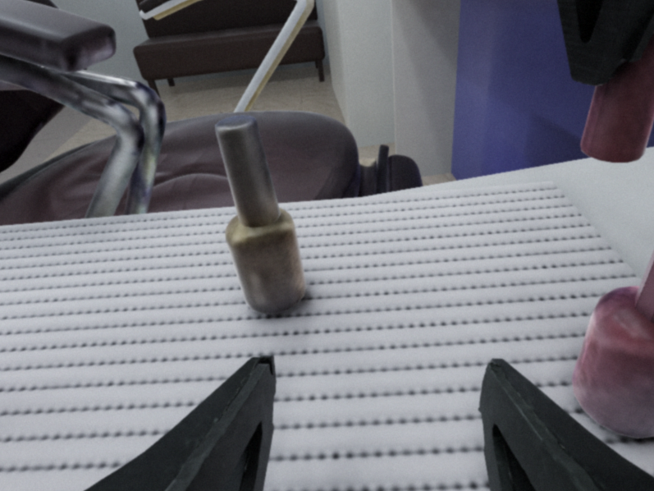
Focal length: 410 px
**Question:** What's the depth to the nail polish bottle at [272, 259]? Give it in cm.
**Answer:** about 15.4 centimetres

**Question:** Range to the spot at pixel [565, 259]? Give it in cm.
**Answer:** about 17.4 centimetres

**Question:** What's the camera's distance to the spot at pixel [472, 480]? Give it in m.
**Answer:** about 0.112 metres

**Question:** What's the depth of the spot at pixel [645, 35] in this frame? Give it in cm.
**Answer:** about 8.2 centimetres

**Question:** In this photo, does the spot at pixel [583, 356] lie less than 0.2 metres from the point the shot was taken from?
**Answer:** yes

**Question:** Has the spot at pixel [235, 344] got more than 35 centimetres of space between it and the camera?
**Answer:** no

